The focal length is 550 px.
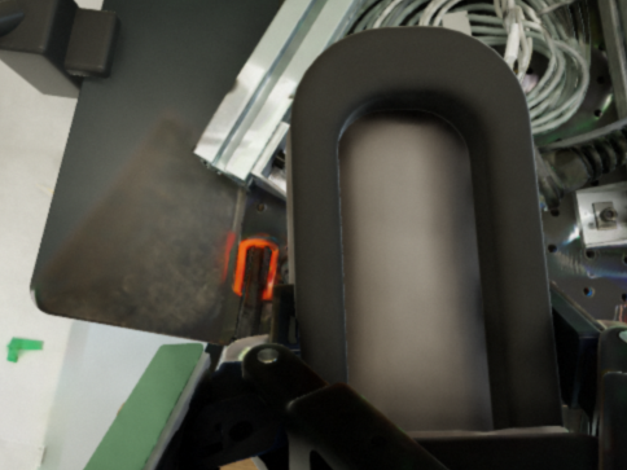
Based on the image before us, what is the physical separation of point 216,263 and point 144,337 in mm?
800

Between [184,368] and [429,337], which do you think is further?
[429,337]

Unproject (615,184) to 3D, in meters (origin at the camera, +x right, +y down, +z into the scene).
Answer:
(0.193, -0.033, 0.363)

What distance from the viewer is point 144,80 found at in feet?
1.336

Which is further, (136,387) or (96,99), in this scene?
(96,99)

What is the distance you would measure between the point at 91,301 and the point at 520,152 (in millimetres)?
325

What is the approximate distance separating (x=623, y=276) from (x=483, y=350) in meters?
0.268

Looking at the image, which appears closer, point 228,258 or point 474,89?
point 474,89

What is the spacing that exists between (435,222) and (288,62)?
0.236 metres

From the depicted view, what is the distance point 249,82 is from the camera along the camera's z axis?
1.148 feet

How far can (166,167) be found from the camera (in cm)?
39.8

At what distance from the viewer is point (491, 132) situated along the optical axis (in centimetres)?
15.0

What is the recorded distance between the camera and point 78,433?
1089 mm

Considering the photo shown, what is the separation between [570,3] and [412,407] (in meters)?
0.359

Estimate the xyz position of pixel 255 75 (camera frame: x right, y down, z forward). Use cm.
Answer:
(-3.8, -10.4, 35.1)

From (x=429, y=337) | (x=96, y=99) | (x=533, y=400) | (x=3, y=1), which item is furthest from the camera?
(x=96, y=99)

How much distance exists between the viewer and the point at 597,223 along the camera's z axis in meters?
0.374

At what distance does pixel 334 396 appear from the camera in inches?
3.95

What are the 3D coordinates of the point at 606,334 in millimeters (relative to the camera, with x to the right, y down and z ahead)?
(65, 22, 127)

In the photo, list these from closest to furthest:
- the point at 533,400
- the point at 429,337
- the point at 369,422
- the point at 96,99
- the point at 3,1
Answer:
the point at 369,422 < the point at 533,400 < the point at 429,337 < the point at 3,1 < the point at 96,99

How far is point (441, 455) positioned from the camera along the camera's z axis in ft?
0.313

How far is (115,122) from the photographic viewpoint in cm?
40.2

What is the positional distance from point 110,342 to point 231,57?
2.829ft
